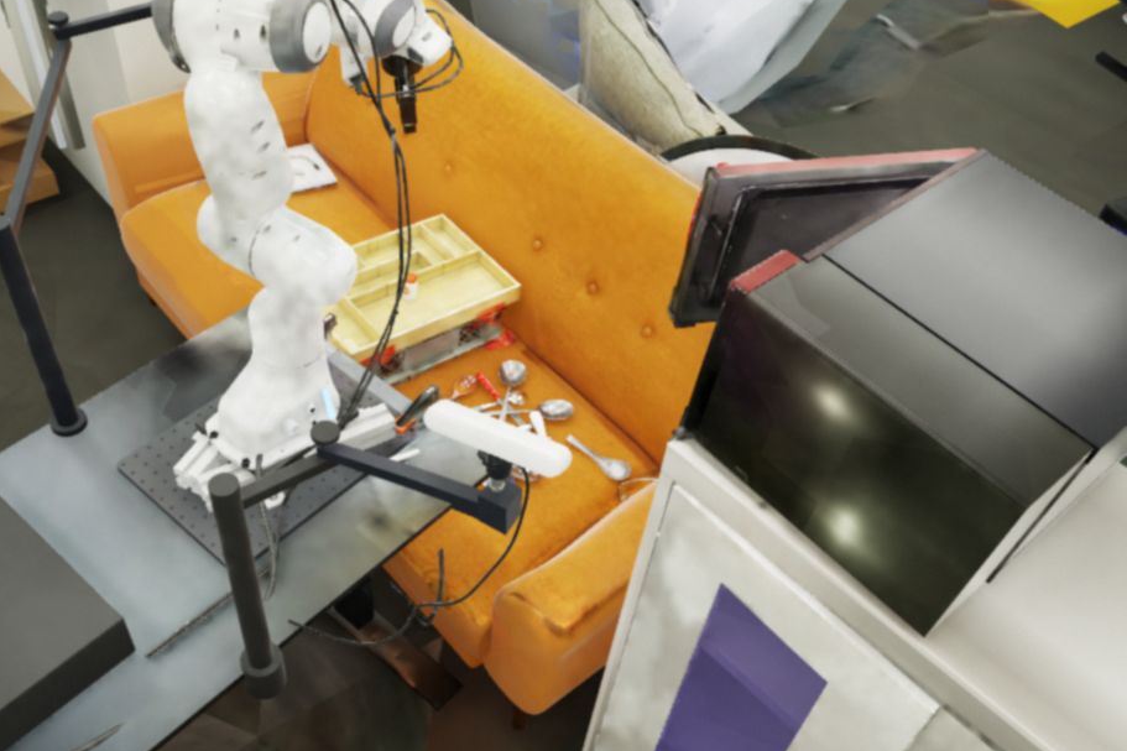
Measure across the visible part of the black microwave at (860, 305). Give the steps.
Actual size ≈ 57.6 cm
Opposite edges: (703, 178), (1089, 489)
Apparent size = √((1089 - 703)² + (489 - 178)²) = 496 px
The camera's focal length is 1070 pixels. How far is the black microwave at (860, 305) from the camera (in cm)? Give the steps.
Distance from the camera = focal length · actual size / apparent size = 1070 · 57.6 / 496 = 124.3 cm
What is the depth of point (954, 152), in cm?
141.4
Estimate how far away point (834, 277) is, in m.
1.233
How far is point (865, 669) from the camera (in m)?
1.322
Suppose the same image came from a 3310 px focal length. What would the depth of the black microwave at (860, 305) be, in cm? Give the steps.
Distance from the camera = focal length · actual size / apparent size = 3310 · 57.6 / 496 = 384.4 cm
